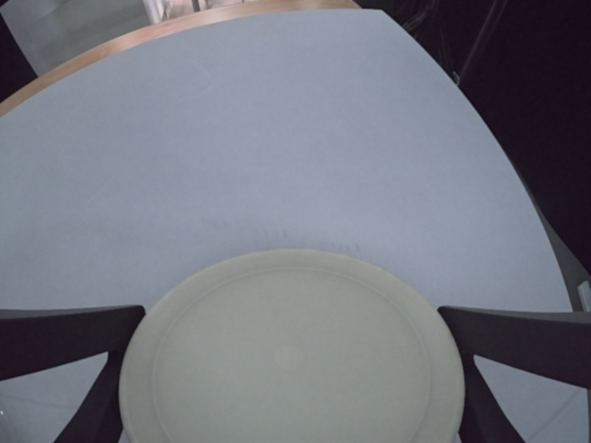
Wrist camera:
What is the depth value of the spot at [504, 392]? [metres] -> 0.093 meters
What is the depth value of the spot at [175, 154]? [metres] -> 0.147 meters
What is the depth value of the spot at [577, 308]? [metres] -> 0.702 meters
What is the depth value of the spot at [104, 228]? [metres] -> 0.127 meters
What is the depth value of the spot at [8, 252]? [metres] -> 0.118 meters
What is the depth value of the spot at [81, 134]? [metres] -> 0.158 meters
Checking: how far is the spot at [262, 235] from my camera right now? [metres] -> 0.127 meters
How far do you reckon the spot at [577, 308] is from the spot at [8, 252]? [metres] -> 1.588 meters
